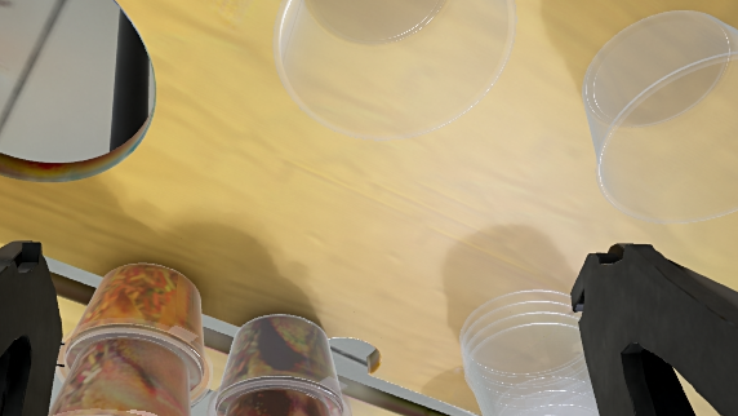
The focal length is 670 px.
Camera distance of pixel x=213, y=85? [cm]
18.5
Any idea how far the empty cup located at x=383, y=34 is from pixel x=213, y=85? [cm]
5.0
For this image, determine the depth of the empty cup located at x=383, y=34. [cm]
17.8
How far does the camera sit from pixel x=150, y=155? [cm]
20.0
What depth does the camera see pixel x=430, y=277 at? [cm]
25.0
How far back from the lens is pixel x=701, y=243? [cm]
24.8
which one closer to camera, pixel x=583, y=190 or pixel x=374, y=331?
pixel x=583, y=190
